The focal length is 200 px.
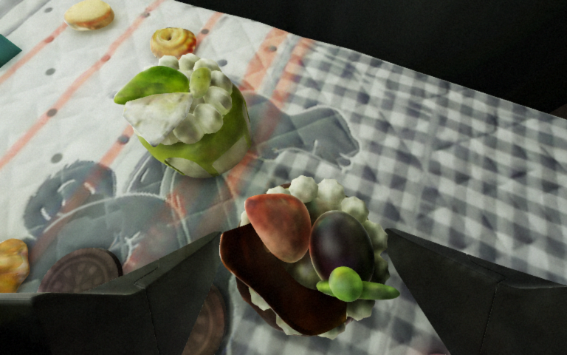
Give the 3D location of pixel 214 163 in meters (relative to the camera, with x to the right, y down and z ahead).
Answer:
(-0.042, -0.009, 0.121)

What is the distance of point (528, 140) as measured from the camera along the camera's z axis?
0.477 ft

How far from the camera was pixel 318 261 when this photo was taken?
0.208 feet

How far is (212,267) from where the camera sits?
0.090 m

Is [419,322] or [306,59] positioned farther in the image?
[306,59]

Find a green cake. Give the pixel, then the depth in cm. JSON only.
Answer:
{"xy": [217, 131], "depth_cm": 10.9}

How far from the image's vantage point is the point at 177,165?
116 millimetres

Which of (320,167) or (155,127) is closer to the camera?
(155,127)

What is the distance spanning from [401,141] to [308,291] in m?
0.129

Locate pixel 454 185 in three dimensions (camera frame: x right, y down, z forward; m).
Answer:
(0.116, 0.005, 0.134)

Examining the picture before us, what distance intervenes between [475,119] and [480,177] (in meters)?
0.049

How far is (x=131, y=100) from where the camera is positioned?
9.7cm

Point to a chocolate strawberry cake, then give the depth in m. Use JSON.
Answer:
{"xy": [303, 290], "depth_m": 0.066}

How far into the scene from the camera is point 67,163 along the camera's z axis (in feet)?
0.475

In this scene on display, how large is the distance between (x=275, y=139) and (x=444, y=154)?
12.3 cm

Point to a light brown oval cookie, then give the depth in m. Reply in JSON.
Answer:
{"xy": [93, 11], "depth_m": 0.189}

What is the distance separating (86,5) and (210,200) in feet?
0.788

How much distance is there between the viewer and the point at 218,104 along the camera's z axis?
0.338ft

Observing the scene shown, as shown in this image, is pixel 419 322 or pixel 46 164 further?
pixel 46 164

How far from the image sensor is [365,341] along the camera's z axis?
0.105 m
